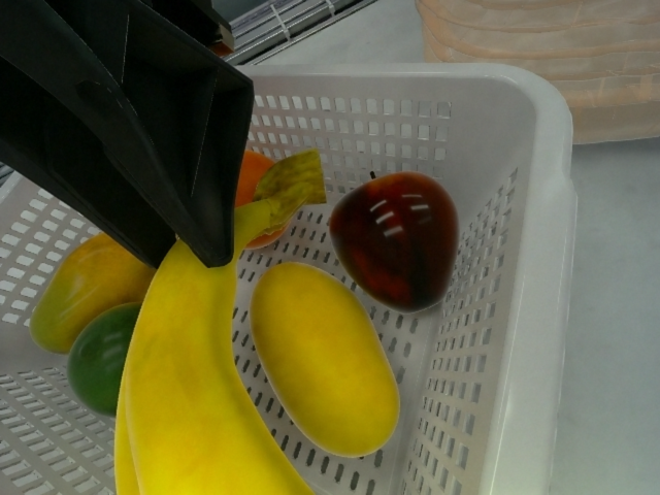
For this image, determine the depth of the dark red apple near x=404, y=267. I need it in cm. Roughly is fine. -> Around 16 cm
Along the viewing direction, how far away is the spot at pixel x=174, y=160, in cm? Roughly is fine. -> Around 11 cm
Is the spot at pixel x=85, y=318 more in the foreground than the yellow mango near x=289, y=331? -> No
Of the spot at pixel x=446, y=87 and the spot at pixel x=326, y=233, which sits deeper in the scene? -> The spot at pixel x=326, y=233
So how far away from us is the spot at pixel x=427, y=334 in this picture, in cm? Roughly is fine. -> Around 20 cm
Work out how far the spot at pixel x=336, y=263 is from the camera's viewpoint. I need it in cm. Roughly is fine. -> Around 25 cm
does the spot at pixel x=331, y=225 sit further than 30 cm away from the lens -> No
